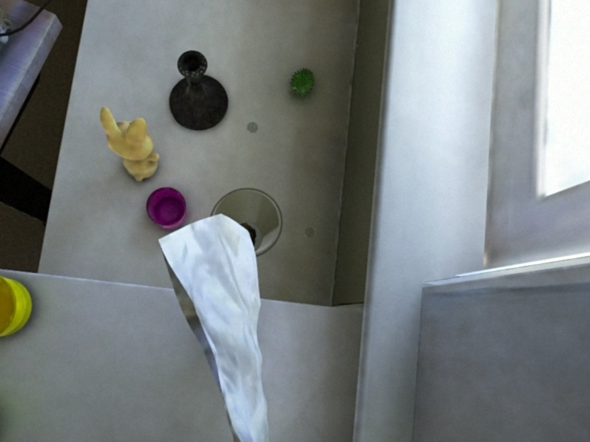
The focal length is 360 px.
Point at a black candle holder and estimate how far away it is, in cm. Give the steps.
Pixel: (201, 92)
Endpoints: (169, 107), (215, 79)
Size in pixels = √((215 − 169)² + (107 − 79)²) = 54 px
Real size ≈ 9.0 cm
Depth = focal length × real size ÷ size in pixels = 360 × 9.0 ÷ 54 = 60.0 cm
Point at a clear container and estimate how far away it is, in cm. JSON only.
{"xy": [234, 206], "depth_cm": 51.1}
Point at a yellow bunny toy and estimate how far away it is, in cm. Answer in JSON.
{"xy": [131, 137], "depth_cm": 46.8}
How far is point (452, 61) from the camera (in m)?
0.300
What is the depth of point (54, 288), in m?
0.346
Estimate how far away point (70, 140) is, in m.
0.582
